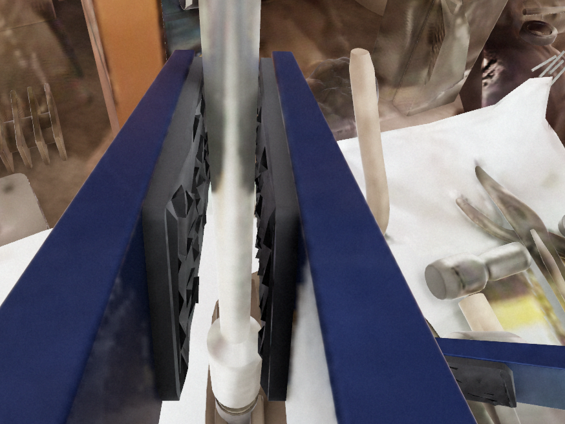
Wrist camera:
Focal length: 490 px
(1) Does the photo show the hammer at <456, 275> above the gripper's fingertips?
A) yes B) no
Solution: B) no
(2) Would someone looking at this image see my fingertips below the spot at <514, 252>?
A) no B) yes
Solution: A) no
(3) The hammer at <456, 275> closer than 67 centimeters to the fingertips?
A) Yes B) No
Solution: A) Yes
